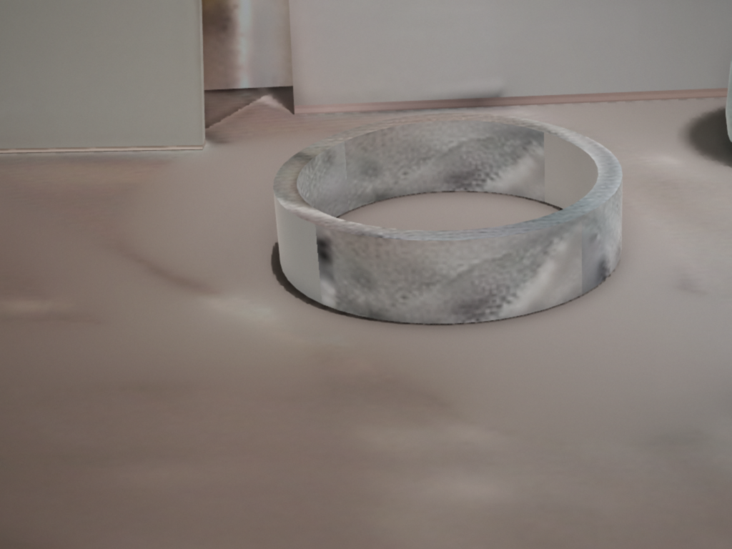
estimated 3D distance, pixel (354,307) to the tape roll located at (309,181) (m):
0.052
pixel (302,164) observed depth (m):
0.382
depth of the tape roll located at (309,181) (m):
0.384
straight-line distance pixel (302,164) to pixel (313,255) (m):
0.042
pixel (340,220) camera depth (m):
0.345
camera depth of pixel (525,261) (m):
0.336
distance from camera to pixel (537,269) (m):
0.338
